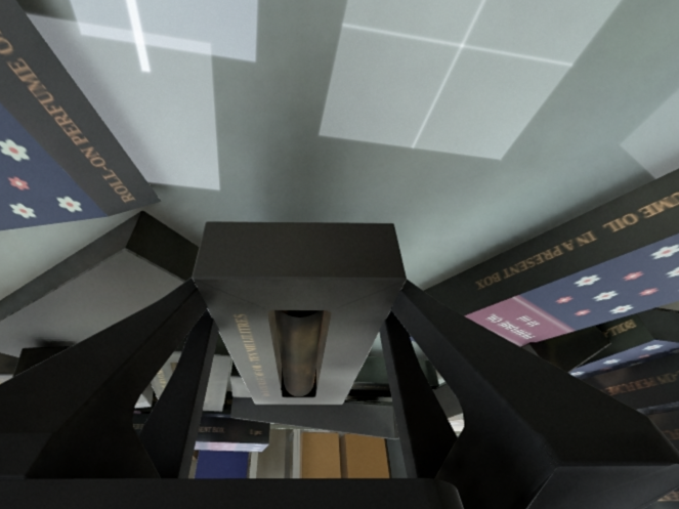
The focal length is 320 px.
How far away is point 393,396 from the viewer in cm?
10.6

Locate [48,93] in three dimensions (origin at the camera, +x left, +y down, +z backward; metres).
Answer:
(0.082, -0.045, -0.078)

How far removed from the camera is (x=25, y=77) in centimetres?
7.3

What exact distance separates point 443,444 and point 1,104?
0.501 feet

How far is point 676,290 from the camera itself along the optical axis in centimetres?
15.3

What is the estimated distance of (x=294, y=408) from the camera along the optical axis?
276mm

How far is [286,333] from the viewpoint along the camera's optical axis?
12.1 centimetres

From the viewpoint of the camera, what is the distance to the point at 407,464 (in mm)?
98

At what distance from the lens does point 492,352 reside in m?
0.07

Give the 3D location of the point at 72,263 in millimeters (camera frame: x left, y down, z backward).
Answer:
(122, 3, -133)

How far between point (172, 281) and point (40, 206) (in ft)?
0.18

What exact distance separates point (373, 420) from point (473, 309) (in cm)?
12.8

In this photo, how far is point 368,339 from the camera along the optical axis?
0.413 ft

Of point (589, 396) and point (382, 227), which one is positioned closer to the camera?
point (589, 396)

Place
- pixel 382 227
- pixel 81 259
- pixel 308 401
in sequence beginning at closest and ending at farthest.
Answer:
pixel 382 227 → pixel 81 259 → pixel 308 401

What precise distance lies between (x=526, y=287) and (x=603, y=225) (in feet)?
0.12

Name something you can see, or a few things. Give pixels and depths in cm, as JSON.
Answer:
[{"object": "dark gray tray box", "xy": [301, 266], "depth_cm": 8.8}]

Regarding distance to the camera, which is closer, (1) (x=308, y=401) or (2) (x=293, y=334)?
(2) (x=293, y=334)
